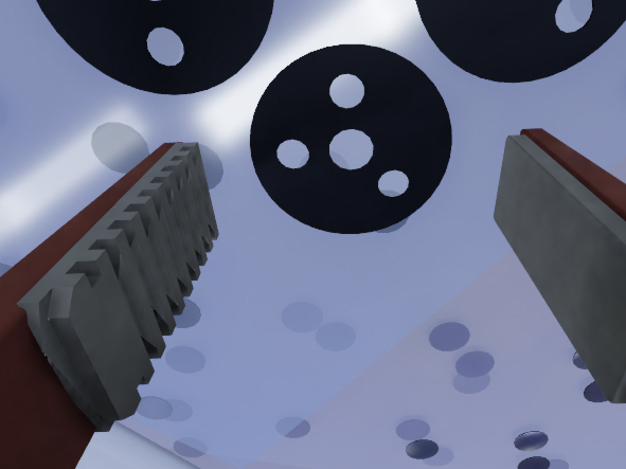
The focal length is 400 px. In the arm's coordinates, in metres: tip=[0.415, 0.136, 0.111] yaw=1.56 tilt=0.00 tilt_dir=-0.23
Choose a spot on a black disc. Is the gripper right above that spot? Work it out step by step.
Black disc: pixel (324, 148)
Where the gripper would land: (351, 148)
Error right in the image ~ -0.007 m
Error up in the image ~ 0.001 m
Image right, in the arm's axes = (cos(yaw), sin(yaw)) = (cos(1.56), sin(1.56)) = (0.011, 1.000)
Image up, in the arm's axes = (-sin(yaw), cos(yaw)) = (-1.000, 0.011)
Move = error right * image right + error up * image up = -0.007 * (0.011, 1.000) + 0.001 * (-1.000, 0.011) = (-0.001, -0.007) m
New position = tip + move = (0.415, 0.136) + (-0.001, -0.007) = (0.414, 0.129) m
Distance to move = sqrt((-0.001)**2 + (-0.007)**2) = 0.007 m
Lined up (within 0.02 m)? 0.007 < 0.02, so yes
